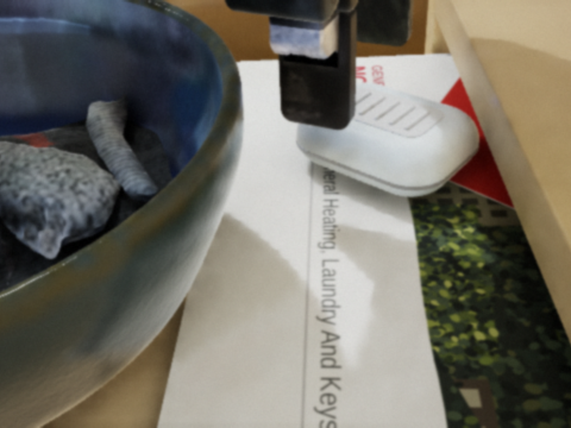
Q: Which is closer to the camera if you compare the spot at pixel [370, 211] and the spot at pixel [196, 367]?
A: The spot at pixel [196, 367].
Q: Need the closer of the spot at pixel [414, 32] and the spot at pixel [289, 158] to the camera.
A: The spot at pixel [289, 158].
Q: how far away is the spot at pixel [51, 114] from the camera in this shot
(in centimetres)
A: About 26 centimetres.
